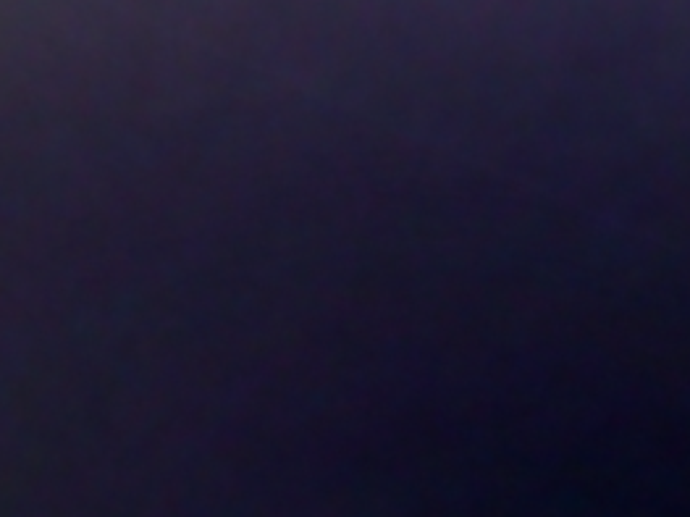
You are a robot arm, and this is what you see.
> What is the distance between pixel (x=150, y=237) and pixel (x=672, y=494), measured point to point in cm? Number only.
37.1
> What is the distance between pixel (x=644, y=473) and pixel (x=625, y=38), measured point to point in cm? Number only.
30.3
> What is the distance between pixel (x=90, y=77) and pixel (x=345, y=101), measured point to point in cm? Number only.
17.2
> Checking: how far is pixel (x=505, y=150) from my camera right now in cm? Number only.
103.0
